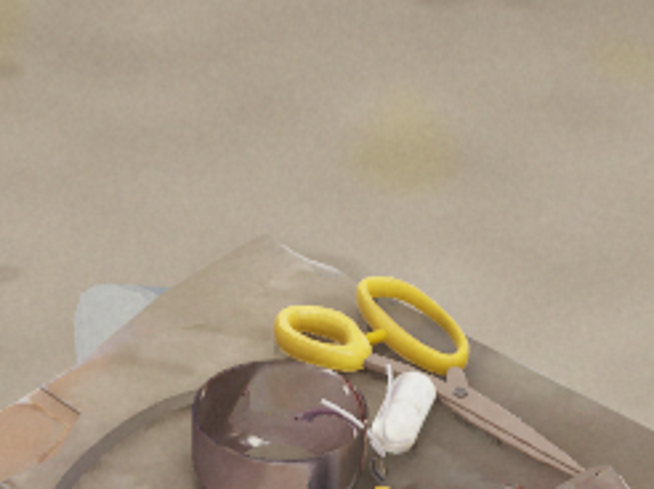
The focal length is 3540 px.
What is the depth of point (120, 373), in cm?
221.1
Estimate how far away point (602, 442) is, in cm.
218.7
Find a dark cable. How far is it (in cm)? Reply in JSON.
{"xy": [112, 437], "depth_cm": 214.0}
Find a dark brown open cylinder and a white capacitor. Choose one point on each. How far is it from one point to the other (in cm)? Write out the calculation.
Dark brown open cylinder: pixel (291, 415), depth ≈ 217.7 cm
White capacitor: pixel (408, 397), depth ≈ 216.5 cm
Offset across the image ≈ 7.3 cm
Depth offset = 217.7 − 216.5 = 1.2 cm
Straight-line distance = √(offset across the image² + depth offset²) = √(7.3² + 1.2²) = 7.4 cm
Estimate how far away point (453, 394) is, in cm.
220.1
